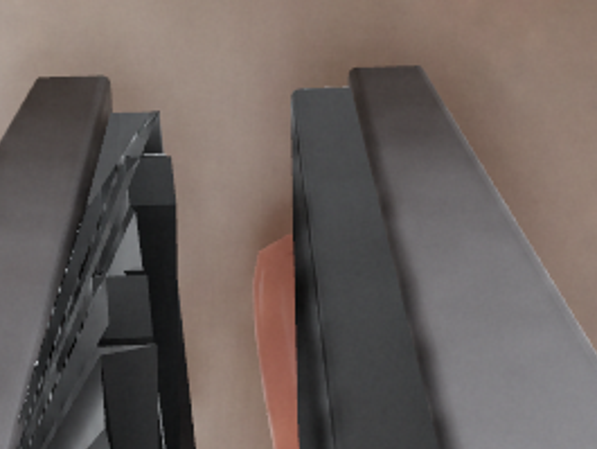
what is distance of point [503, 265] to the camera
(Unit: m)
0.059m
What's the depth to point [212, 197]? (Unit: m)
0.090m
How much distance lies between point [404, 233] and point [215, 247], point to point? (Unit: m)
0.029m
Of point [404, 233] and point [215, 247], which has the smaller depth?
Point [404, 233]
